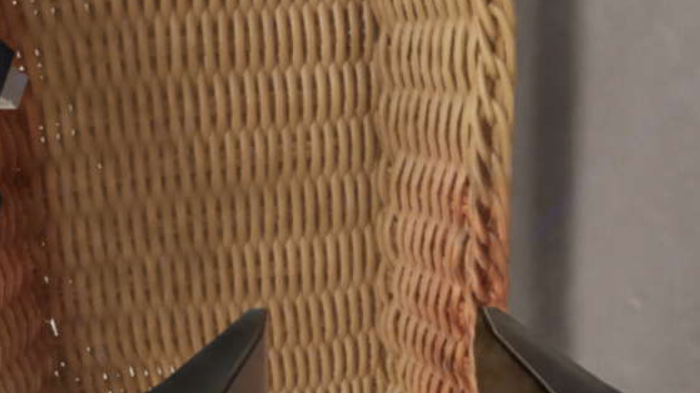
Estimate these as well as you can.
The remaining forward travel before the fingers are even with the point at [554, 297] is 168 mm.
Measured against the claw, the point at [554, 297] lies right.
